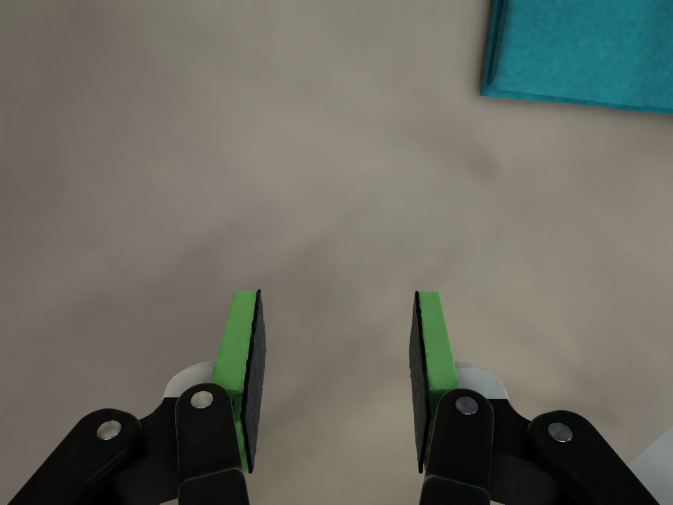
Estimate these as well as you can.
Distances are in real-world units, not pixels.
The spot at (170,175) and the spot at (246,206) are 33 mm apart.
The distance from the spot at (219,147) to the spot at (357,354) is 118 mm.
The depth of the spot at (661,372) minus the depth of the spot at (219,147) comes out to 111 mm.
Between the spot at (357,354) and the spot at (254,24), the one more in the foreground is the spot at (254,24).
